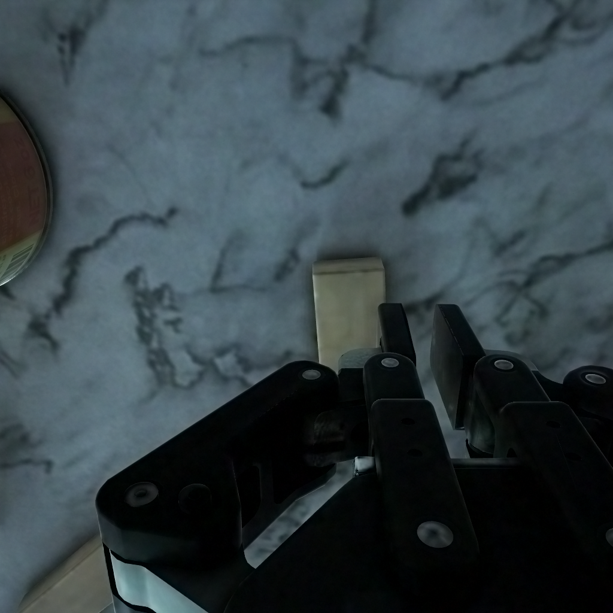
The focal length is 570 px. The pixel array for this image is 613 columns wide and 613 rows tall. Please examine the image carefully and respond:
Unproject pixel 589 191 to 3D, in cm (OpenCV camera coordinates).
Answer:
(9.9, -4.0, 19.7)

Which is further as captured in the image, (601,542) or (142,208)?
(142,208)

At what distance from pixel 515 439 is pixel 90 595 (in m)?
0.23

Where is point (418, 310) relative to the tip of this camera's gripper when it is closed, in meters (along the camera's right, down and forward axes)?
(0.009, -0.006, 0.039)

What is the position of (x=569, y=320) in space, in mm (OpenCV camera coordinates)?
(100, 5, 216)

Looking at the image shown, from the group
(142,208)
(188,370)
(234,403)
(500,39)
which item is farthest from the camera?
(188,370)

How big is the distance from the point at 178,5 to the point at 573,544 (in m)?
0.18

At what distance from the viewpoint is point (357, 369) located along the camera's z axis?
14.0cm

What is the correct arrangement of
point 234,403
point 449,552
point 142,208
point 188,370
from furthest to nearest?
point 188,370
point 142,208
point 234,403
point 449,552

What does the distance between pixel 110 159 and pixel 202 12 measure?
0.187ft

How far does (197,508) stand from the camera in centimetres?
8.6

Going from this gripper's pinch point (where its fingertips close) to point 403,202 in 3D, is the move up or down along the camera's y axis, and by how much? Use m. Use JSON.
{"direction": "up", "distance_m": 0.045}

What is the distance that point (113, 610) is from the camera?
0.904ft

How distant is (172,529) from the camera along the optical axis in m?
0.09

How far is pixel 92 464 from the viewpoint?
0.798 feet

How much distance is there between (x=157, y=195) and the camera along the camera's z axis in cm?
20.0

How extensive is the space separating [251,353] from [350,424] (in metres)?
0.10

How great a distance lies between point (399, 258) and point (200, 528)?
142 mm

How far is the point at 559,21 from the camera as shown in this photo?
0.18 metres

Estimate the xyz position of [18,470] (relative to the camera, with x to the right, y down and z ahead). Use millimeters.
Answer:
(-125, 71, 245)

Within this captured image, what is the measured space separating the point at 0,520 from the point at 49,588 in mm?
38

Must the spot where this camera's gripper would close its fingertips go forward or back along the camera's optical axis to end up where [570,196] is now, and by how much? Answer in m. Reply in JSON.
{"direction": "forward", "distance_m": 0.022}

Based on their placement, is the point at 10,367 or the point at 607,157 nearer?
the point at 607,157

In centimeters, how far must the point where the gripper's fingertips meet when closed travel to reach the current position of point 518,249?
6.0

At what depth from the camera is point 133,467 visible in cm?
9.6

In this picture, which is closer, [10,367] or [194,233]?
[194,233]

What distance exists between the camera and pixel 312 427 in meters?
0.12
